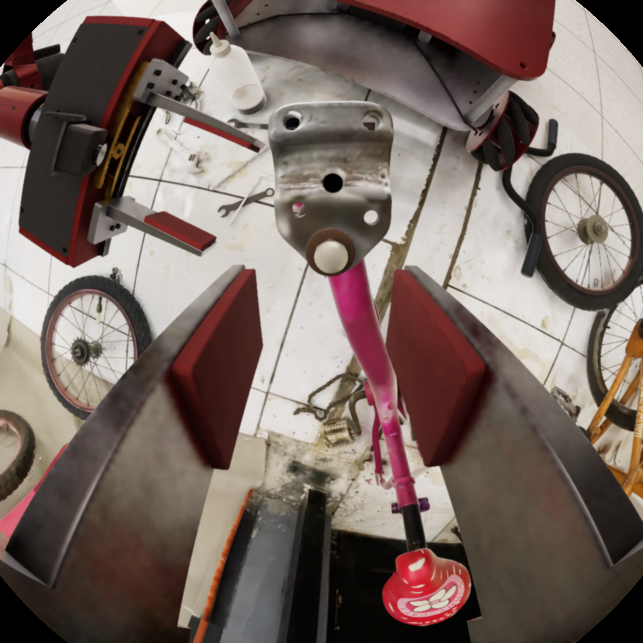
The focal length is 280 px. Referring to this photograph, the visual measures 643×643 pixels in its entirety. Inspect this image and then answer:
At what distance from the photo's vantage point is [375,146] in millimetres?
101

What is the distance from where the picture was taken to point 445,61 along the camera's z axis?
327 mm

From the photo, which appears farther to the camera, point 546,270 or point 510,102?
point 546,270

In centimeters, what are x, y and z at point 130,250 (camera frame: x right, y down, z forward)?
(-47.5, -17.6, 57.6)

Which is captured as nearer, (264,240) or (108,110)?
(108,110)

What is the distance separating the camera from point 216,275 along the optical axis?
58.2 cm

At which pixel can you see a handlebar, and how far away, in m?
[531,256], 0.476 m

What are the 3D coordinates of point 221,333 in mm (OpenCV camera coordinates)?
(-16, 2, 44)

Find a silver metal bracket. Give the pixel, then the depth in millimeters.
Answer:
(329, 189), 118 millimeters

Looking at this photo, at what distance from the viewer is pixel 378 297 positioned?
0.578 meters

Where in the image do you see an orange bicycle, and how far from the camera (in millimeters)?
[634, 346], 359 millimeters

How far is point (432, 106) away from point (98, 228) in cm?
49.7

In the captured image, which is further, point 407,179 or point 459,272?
point 459,272

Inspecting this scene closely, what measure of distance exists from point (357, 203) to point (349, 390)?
55.5 cm

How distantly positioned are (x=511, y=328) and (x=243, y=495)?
32.06 inches

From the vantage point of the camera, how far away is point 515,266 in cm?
54.8

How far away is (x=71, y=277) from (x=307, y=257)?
878mm

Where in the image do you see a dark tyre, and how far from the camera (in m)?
(19,422), 0.455 m

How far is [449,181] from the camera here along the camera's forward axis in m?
0.519

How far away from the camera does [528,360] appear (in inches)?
23.33

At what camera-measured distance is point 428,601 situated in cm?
18.8
